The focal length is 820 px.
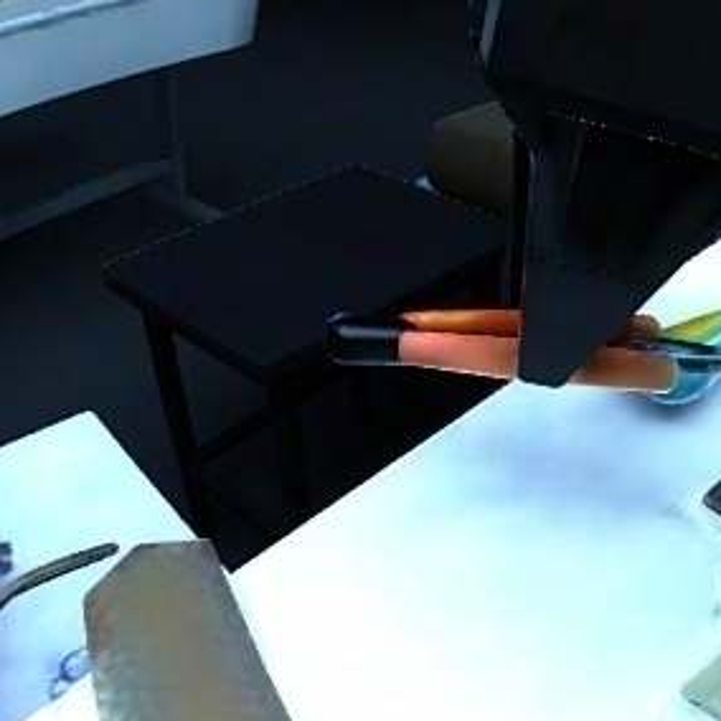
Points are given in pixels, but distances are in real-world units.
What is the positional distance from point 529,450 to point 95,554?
0.135 m

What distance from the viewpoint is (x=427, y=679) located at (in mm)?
179

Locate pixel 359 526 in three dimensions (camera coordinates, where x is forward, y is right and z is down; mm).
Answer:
(220, -1, 45)

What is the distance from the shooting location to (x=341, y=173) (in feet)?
3.713

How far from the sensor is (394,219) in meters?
1.000

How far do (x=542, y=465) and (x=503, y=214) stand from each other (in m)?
0.806

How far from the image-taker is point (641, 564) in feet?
0.675

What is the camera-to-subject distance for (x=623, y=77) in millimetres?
76

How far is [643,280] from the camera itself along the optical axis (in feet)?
0.511

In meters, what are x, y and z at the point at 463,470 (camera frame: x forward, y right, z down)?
(0.237, 0.030, 0.033)

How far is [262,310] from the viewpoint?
0.805 m

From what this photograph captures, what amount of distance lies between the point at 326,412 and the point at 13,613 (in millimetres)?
887

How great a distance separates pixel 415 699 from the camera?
0.573 feet
